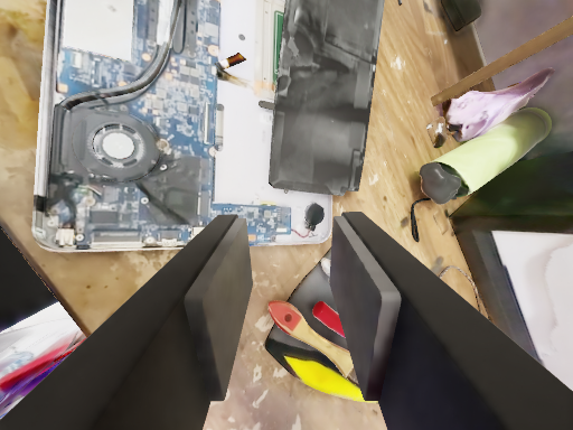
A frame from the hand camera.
1. Is the green folded umbrella at 437,175 less than 18 cm out from the lens?
Nope.
2. Please determine whether the black laptop battery at 315,151 is closer to the camera than the point at 517,102.
Yep.
3. I need the actual distance from the black laptop battery at 315,151 to the paint brush at 289,317, not the on-screen one. [centimetres] A rough figure will do. Just the number.
17
4. How far does the paint brush at 289,317 lie from the point of view of this shot (centimetres)? A rough figure will do. Just the number.
19
5. How far off is the point at 100,166 from whoever took this picture (centimetres)? A rough figure will do. Just the number.
15
6. From where the camera is, is the point at 347,111 the more distant one compared to the point at 86,127?
Yep.
7. Work out how far the point at 130,204 is from the camera's viewpoint. [centimetres] A rough figure will do. Just the number.
15
8. Roughly how far is the point at 517,102 from the green folded umbrella at 437,175 in the actual scene (centimetres)? A rough figure will do. Just the number.
17
